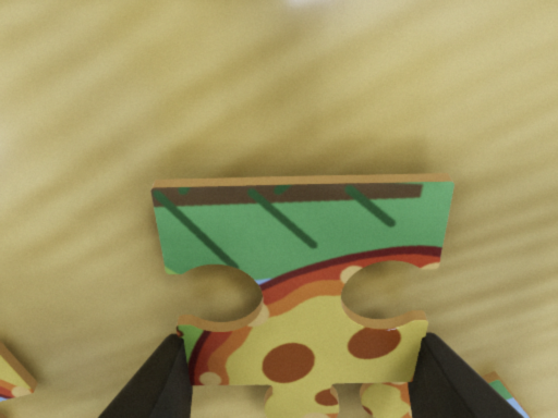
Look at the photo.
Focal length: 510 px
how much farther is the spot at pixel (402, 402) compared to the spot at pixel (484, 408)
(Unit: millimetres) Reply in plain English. 47 mm more distance.
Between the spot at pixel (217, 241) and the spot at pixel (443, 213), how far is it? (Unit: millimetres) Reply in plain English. My estimate is 33 mm.
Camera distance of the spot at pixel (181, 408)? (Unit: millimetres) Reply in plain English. I'd say 86 mm.
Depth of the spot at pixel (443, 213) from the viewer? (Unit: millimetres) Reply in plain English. Its depth is about 74 mm.
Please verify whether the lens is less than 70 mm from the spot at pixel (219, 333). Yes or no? No.
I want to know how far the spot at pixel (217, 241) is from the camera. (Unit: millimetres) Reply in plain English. The spot at pixel (217, 241) sits about 76 mm away.
